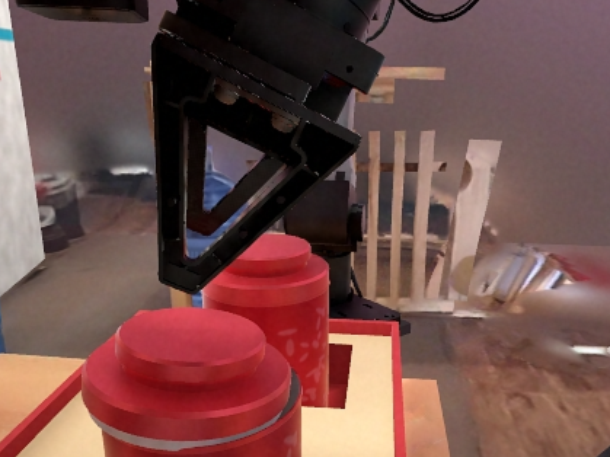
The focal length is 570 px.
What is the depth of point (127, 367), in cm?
24.3
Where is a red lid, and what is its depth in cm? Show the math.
Location: (163, 374)
Opposite edges: (81, 379), (290, 379)
Size in the image = 290 - 81 = 209 px
Actual size ≈ 9.1 cm
Distance from the camera = focal length * actual size / size in the image = 570 * 9.1 / 209 = 24.8 cm
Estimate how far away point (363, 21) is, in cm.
21.5
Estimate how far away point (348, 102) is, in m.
0.628
